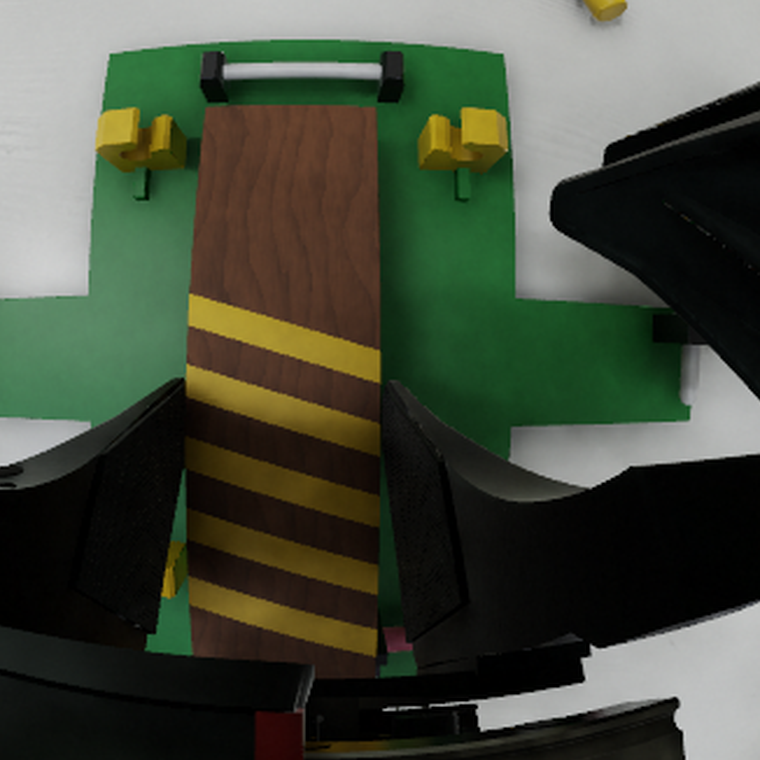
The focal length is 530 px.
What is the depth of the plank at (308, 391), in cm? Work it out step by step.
Real size ~ 5.3 cm
Edge pixels: (186, 391), (380, 391)
Size in pixels = 380 - 186 = 194 px
Distance = focal length * real size / size in pixels = 530 * 5.3 / 194 = 14.5 cm
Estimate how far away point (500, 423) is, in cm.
19.0
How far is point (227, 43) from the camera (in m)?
0.176
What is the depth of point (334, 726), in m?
0.065
